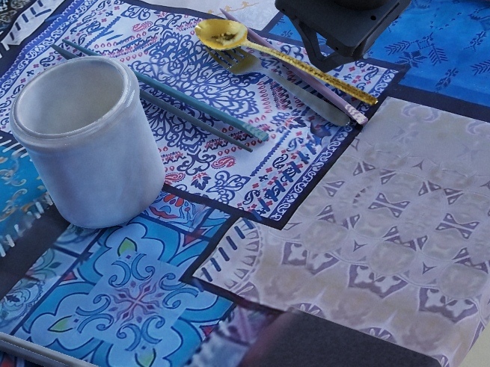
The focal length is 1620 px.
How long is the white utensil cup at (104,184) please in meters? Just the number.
0.13
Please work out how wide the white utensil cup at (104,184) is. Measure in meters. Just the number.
0.09
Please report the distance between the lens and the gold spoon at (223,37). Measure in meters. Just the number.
1.31
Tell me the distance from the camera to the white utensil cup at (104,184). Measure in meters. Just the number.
1.16
